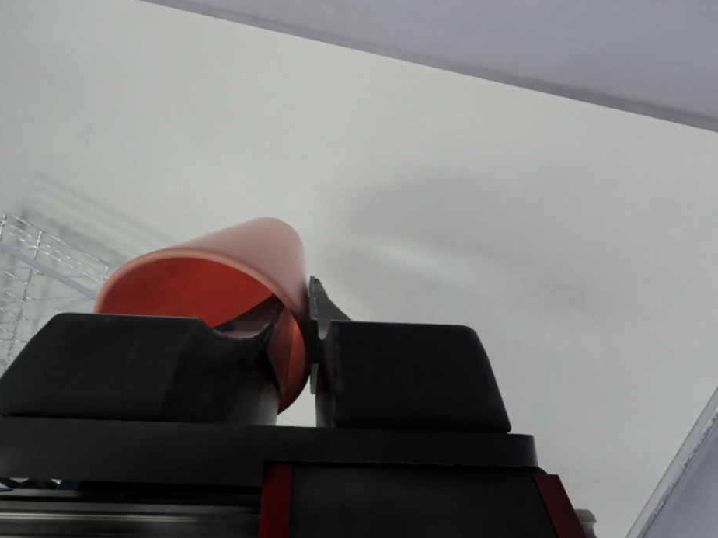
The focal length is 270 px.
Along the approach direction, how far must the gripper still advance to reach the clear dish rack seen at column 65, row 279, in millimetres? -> 71 mm
